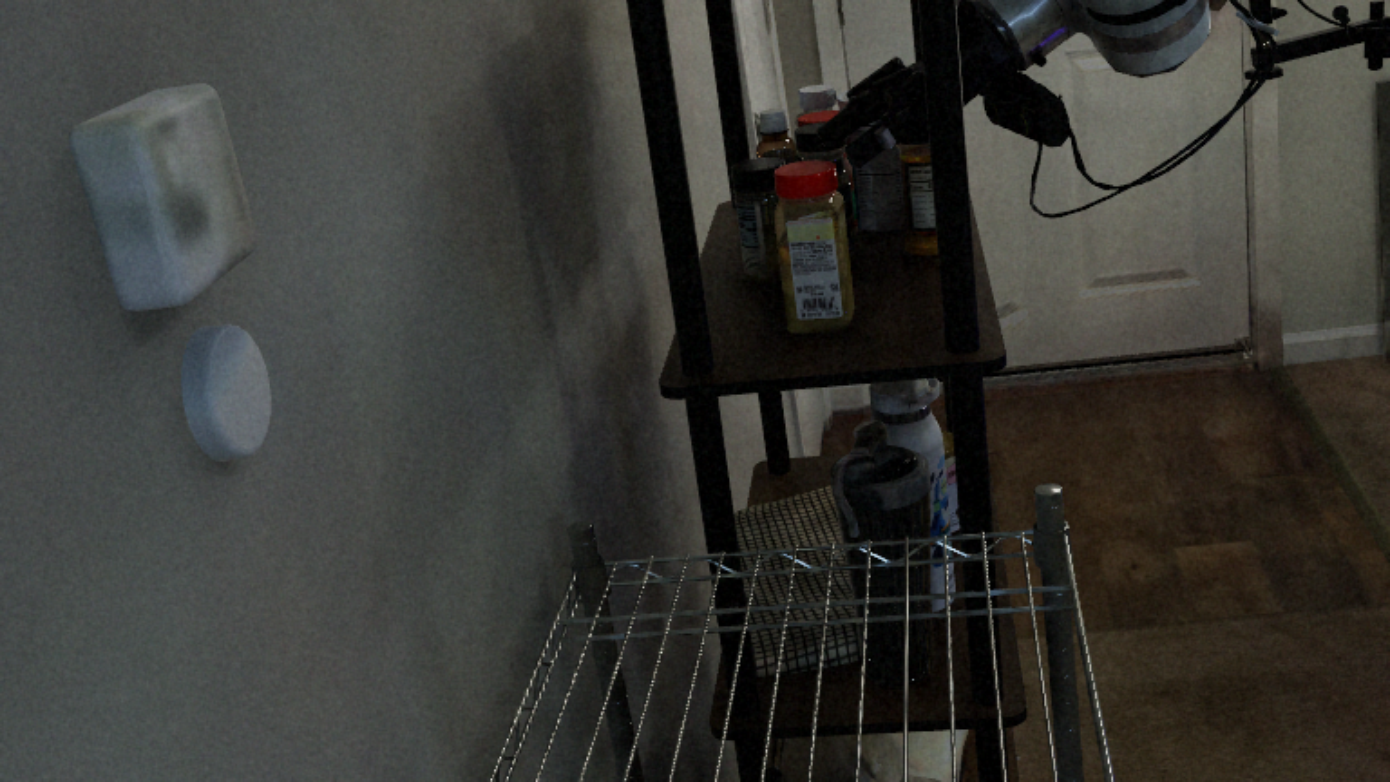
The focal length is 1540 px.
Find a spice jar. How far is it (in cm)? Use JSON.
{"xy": [815, 288], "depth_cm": 137.2}
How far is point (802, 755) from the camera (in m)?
1.738
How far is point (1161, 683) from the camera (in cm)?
265.9
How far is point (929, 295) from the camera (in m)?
1.447
